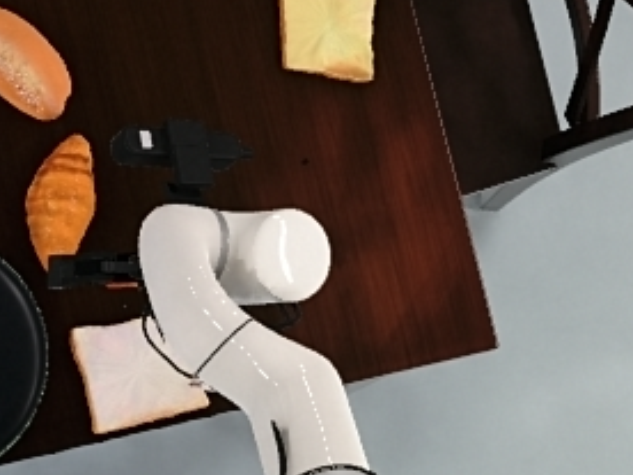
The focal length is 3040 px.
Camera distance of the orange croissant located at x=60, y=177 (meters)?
3.17
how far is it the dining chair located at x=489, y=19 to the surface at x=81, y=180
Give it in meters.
0.73
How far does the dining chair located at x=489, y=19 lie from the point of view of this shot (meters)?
3.70
